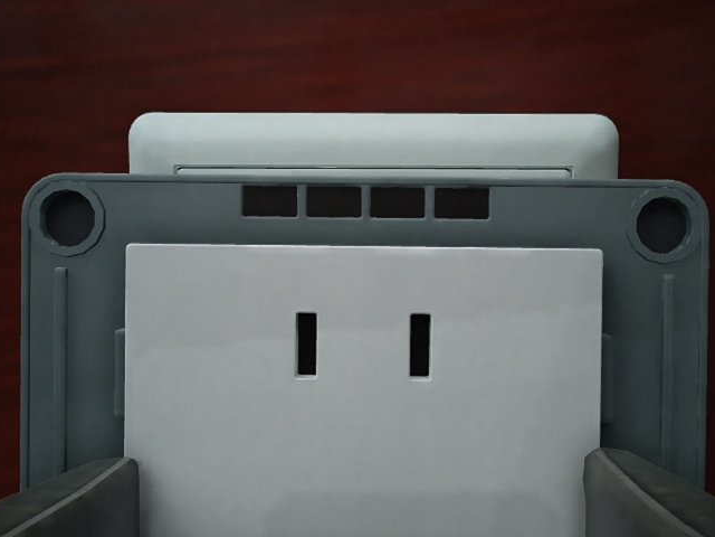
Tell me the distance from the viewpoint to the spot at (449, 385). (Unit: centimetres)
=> 9.1
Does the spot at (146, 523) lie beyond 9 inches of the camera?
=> Nope
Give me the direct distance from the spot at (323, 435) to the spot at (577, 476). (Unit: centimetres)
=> 2.9
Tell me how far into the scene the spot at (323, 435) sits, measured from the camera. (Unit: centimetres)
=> 9.2
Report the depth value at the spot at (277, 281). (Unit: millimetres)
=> 91
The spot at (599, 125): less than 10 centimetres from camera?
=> Nope
